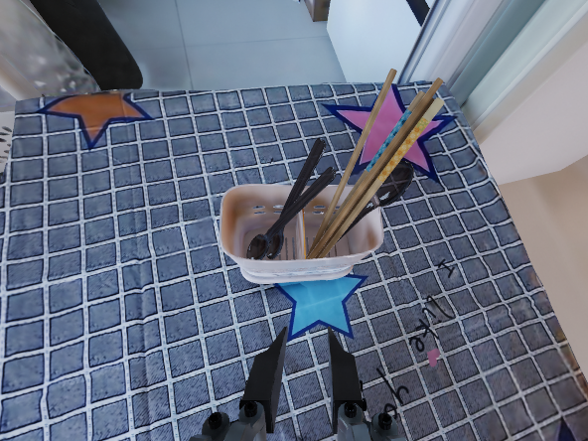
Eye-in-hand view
[request] Please report the distance between the lens and the black spoon seen at [262, 241].
[reply] 33.5 cm
[request] Tell me the gap between the fingertips and the orange patterned chopstick seen at [402, 148].
[reply] 17.7 cm
[request] Tell me whether the plain wooden chopstick seen at [388, 78] is above or below the gripper axis in the wrist view, and how far.
[reply] 17.1 cm up
